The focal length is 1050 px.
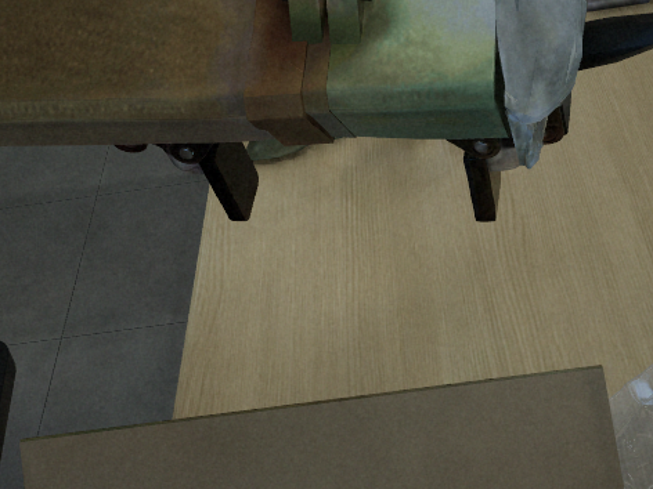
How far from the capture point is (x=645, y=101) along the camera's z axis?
1.082 m

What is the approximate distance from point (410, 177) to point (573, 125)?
0.591 ft

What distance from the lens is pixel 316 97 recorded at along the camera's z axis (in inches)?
7.37

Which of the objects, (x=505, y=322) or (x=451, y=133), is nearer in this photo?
(x=451, y=133)

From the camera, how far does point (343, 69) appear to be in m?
0.186

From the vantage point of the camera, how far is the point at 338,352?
85.4cm

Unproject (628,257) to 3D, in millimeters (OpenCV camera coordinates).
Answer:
(258, 11, 895)

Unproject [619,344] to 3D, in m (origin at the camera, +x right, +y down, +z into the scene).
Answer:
(0.228, 0.078, 0.816)

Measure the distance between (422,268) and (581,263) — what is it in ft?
0.448

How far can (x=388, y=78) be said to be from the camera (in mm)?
183

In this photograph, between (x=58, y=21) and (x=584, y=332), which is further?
(x=584, y=332)

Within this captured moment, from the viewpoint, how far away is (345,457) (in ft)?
1.139

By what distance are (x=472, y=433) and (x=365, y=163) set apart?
0.736 m

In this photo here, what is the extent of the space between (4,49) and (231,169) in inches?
6.66

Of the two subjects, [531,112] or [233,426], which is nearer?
[531,112]

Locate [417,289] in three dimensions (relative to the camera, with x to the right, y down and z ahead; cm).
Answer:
(7.8, 3.9, 90.2)

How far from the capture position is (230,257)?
975 millimetres

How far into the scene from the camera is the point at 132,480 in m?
0.353

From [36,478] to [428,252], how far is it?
619mm

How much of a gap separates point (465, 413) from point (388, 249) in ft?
1.994

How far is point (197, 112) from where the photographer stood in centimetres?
19.5

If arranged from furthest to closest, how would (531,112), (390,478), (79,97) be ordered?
(390,478) → (79,97) → (531,112)

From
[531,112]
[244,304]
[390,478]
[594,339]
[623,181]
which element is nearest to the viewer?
[531,112]
